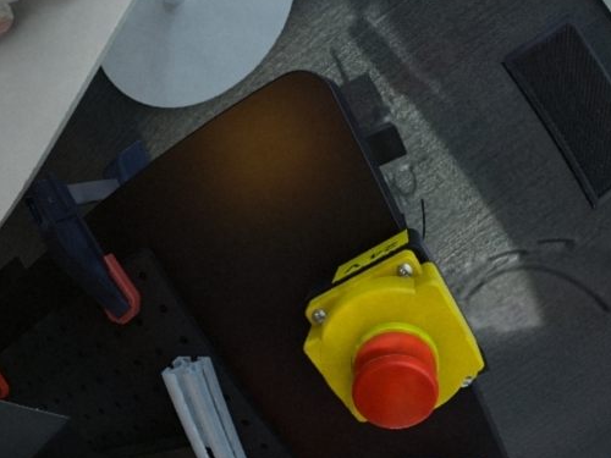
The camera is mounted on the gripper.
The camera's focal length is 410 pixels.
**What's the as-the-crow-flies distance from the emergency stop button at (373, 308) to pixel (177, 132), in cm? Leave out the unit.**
106.5

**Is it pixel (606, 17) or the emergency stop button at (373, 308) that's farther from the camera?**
pixel (606, 17)

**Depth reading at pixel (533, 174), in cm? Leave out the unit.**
95.9

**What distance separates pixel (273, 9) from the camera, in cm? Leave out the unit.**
97.1

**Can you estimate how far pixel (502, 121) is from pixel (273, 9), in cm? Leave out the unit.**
66.1

